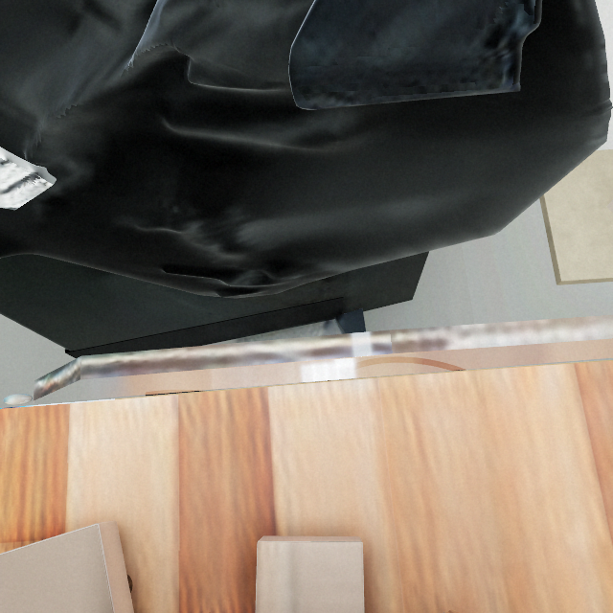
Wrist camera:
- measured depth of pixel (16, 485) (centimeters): 17
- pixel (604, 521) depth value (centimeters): 16
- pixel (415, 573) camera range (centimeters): 16
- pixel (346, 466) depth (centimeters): 17
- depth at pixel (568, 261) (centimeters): 74
